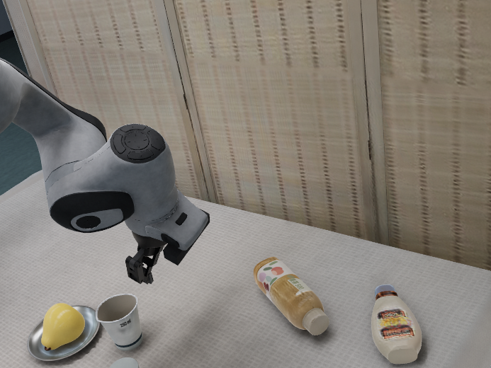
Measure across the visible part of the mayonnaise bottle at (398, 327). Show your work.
Real span ~ 7.4 cm
Endpoints: (371, 327), (419, 327)
Span in pixels = 419 - 371 = 48 px
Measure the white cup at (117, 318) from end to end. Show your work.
Real span ~ 9.9 cm
Endpoints: (115, 295), (122, 350)
Span in pixels = sqrt((122 - 115)**2 + (350 - 295)**2) = 55 px
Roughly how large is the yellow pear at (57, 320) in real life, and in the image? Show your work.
Real span ~ 7.3 cm
Endpoints: (51, 307), (68, 342)
Span in pixels = sqrt((68 - 51)**2 + (342 - 307)**2) = 39 px
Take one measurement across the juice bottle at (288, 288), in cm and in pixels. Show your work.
Real span ~ 6.6 cm
Endpoints: (274, 304), (299, 278)
Span in pixels = sqrt((299 - 274)**2 + (304 - 278)**2) = 36 px
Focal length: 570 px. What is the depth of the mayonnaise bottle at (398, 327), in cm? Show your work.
Distance from the camera = focal length * real span / span in pixels = 570 * 7.4 / 48 = 87.9 cm
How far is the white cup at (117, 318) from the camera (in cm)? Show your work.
Distance from the camera = focal length * real span / span in pixels = 570 * 9.9 / 55 = 102.6 cm
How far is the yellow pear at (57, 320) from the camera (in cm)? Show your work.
Distance from the camera = focal length * real span / span in pixels = 570 * 7.3 / 39 = 106.7 cm
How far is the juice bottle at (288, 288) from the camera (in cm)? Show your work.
Distance from the camera = focal length * real span / span in pixels = 570 * 6.6 / 36 = 104.5 cm
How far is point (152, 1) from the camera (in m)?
1.322
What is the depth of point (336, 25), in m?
1.107
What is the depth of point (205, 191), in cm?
157.1
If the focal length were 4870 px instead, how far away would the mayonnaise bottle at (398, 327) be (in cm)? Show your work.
Distance from the camera = focal length * real span / span in pixels = 4870 * 7.4 / 48 = 750.8 cm
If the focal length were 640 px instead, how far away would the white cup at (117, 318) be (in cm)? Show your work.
Distance from the camera = focal length * real span / span in pixels = 640 * 9.9 / 55 = 115.2 cm
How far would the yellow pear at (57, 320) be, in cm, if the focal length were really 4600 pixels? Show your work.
Distance from the camera = focal length * real span / span in pixels = 4600 * 7.3 / 39 = 861.0 cm
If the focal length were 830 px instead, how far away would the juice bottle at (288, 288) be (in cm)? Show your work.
Distance from the camera = focal length * real span / span in pixels = 830 * 6.6 / 36 = 152.2 cm
